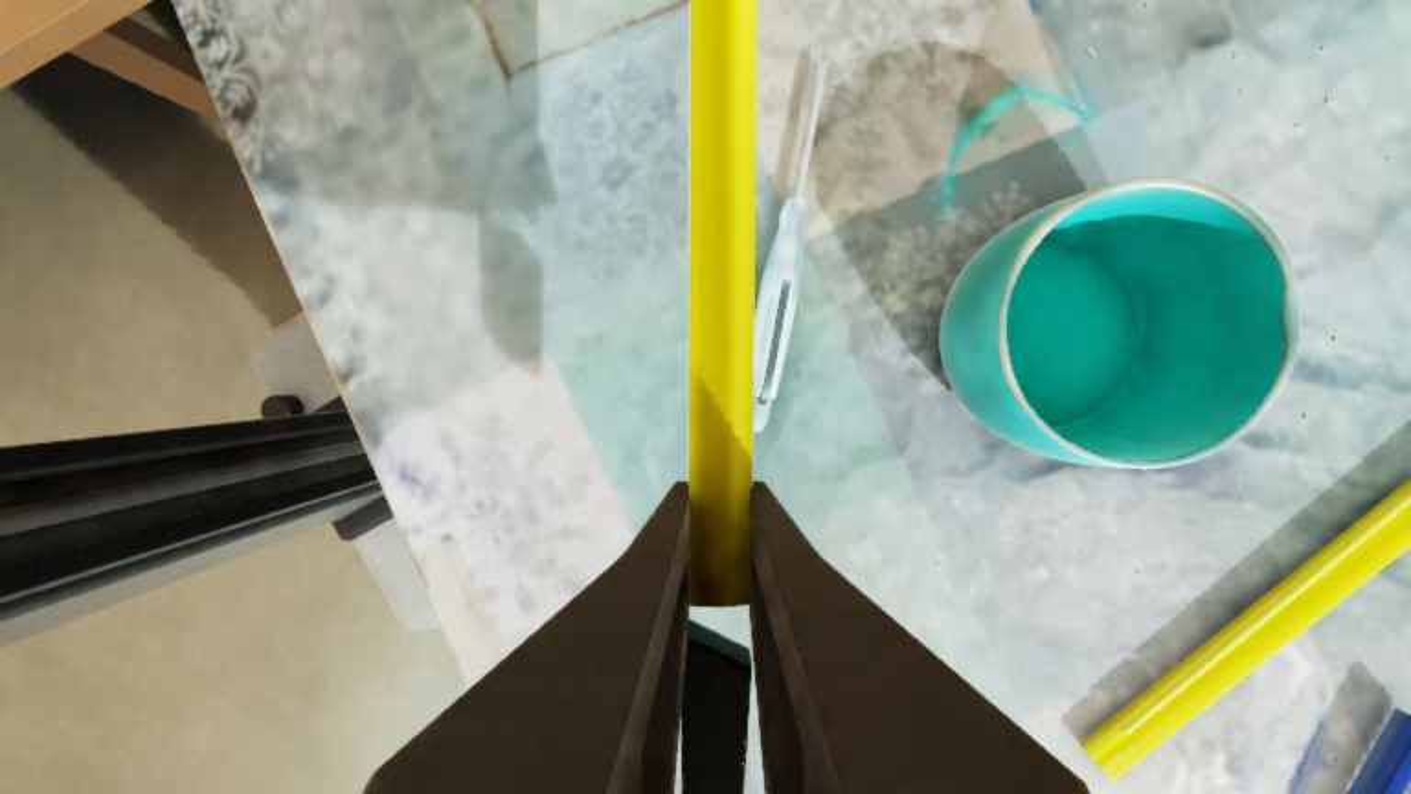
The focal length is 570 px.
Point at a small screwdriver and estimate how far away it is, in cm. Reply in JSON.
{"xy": [783, 269], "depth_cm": 18.5}
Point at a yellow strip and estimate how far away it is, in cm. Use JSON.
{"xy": [1378, 544], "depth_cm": 18.1}
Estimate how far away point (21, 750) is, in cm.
102.6
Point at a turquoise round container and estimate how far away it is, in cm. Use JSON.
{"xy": [1180, 355], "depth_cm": 17.5}
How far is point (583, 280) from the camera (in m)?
0.201
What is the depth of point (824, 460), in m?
0.199
